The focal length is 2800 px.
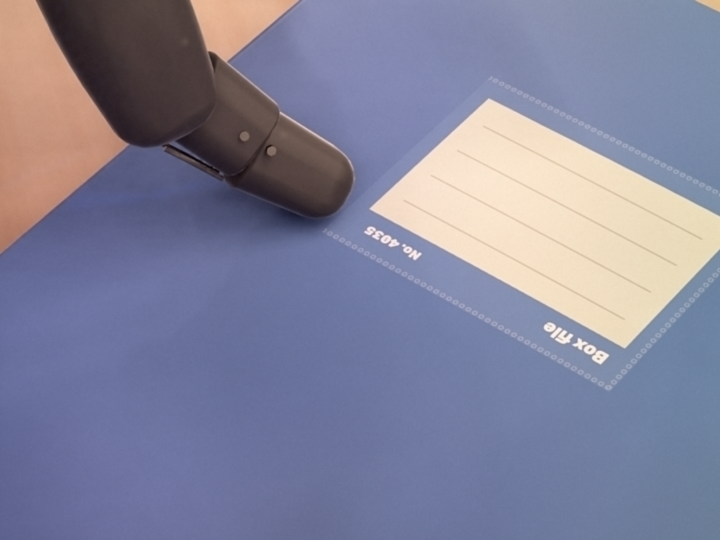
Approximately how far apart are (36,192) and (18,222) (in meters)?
0.013

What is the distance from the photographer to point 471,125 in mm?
763

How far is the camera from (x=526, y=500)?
67.5 cm

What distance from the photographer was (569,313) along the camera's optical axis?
2.344 feet

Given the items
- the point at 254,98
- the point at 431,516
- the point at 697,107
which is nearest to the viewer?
the point at 431,516

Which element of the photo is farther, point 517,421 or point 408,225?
point 408,225

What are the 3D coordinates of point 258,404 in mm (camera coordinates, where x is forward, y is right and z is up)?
(697, -25, -34)

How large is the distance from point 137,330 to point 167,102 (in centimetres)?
6.0

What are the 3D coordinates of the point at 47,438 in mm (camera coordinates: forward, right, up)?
(693, -77, -42)

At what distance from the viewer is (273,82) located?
2.555 feet

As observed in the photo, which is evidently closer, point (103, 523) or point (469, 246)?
point (103, 523)

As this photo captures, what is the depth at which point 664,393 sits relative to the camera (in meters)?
0.696

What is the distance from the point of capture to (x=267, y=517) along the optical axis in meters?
0.673

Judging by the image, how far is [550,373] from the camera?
701mm

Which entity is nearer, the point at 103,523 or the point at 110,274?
the point at 103,523

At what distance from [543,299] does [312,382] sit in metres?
0.064

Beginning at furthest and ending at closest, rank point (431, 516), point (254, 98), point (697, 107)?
point (697, 107) → point (254, 98) → point (431, 516)

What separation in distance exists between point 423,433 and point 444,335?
33 mm

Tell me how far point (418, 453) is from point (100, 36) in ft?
0.421

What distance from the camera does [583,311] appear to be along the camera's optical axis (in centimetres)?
71.5

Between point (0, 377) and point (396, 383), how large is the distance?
0.100 metres

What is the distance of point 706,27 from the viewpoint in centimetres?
78.8

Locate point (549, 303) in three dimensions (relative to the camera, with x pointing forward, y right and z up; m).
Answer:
(0.717, 0.048, -0.009)
